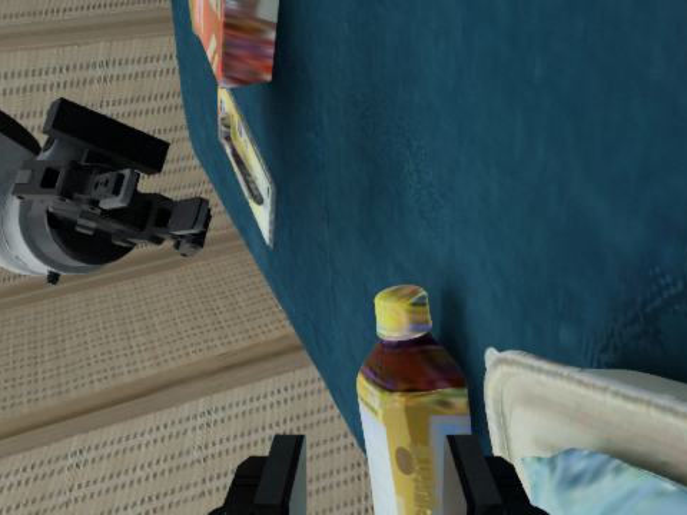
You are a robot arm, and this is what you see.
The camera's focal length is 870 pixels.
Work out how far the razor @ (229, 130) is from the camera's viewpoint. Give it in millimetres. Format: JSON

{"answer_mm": 977}

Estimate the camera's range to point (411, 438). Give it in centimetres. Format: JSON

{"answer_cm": 52.8}

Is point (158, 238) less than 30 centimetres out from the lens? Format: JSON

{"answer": false}

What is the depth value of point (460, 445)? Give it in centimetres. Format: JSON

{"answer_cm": 18.6}

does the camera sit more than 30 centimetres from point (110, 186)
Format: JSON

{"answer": true}

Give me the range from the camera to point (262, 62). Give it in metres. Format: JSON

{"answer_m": 0.784}

